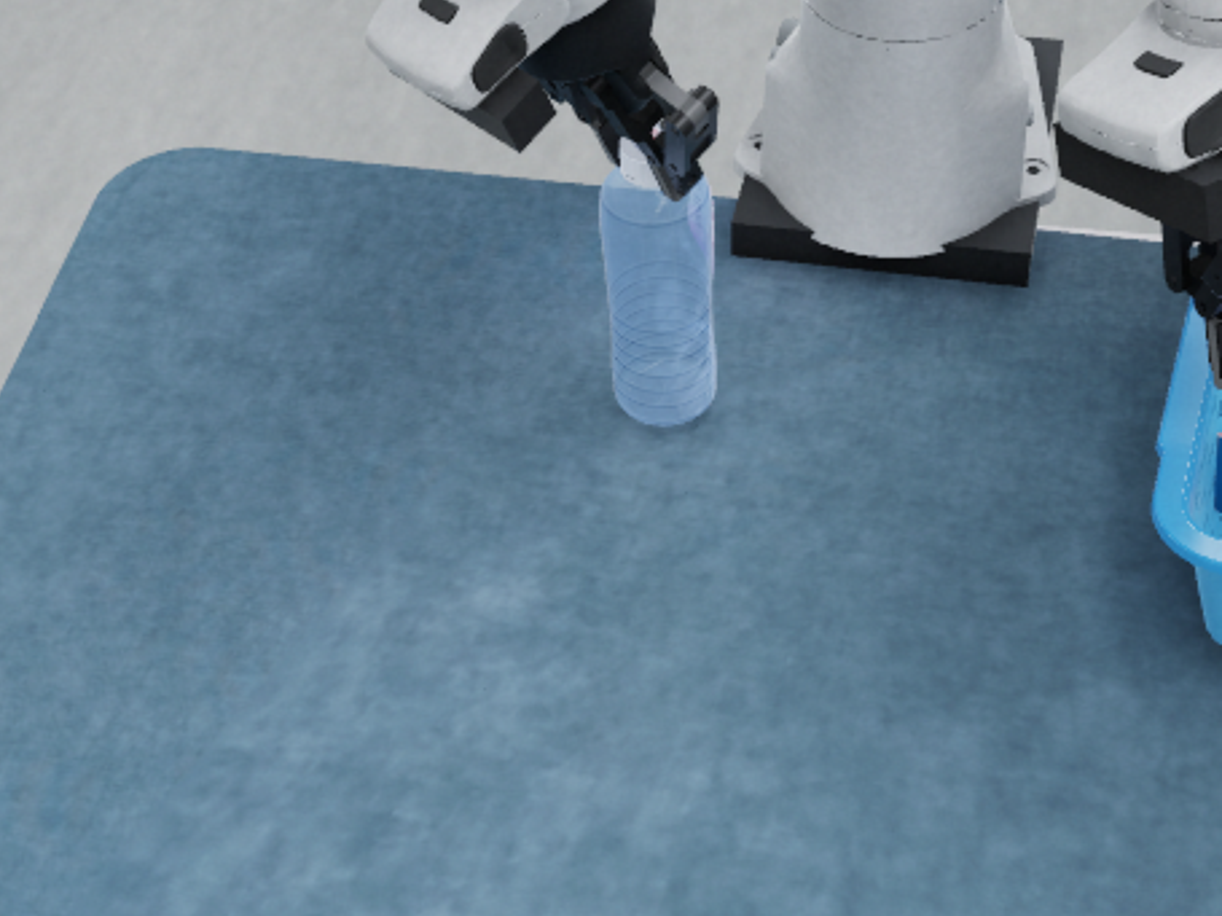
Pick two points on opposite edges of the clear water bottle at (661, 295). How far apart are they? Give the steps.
True size ≈ 5.4 cm
Edges: (607, 297), (711, 295)
Apparent size = √((711 - 607)² + (297 - 295)²) = 104 px
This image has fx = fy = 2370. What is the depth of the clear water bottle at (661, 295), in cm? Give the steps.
Depth = focal length × true size / apparent size = 2370 × 5.4 / 104 = 123.1 cm
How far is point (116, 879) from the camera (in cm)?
114.0
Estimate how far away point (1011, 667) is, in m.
1.169
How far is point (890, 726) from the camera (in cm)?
115.2
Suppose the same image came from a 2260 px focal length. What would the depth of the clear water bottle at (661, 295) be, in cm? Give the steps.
Depth = focal length × true size / apparent size = 2260 × 5.4 / 104 = 117.3 cm
